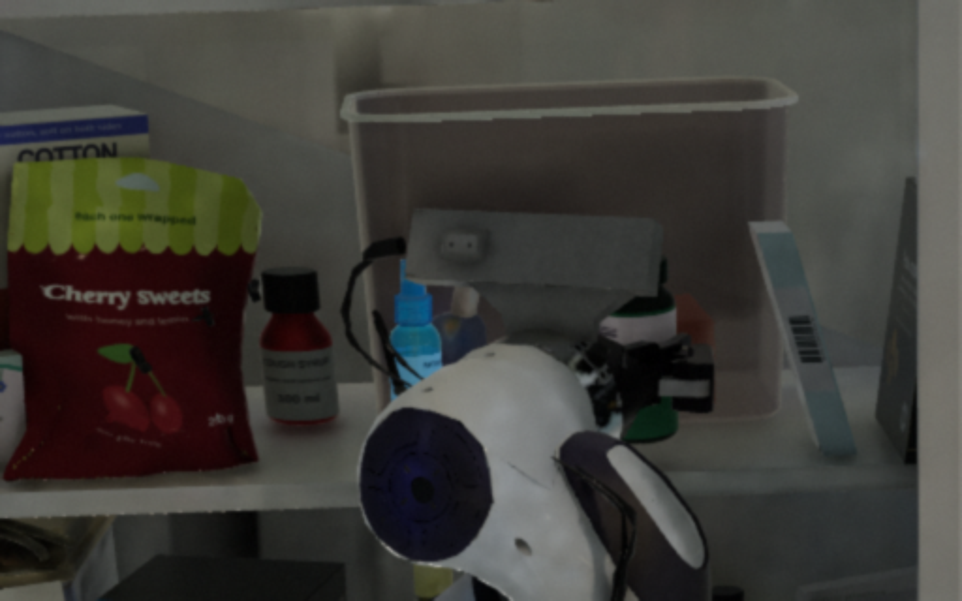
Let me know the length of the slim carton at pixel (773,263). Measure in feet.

about 0.5 feet

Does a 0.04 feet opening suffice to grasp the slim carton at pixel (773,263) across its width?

no

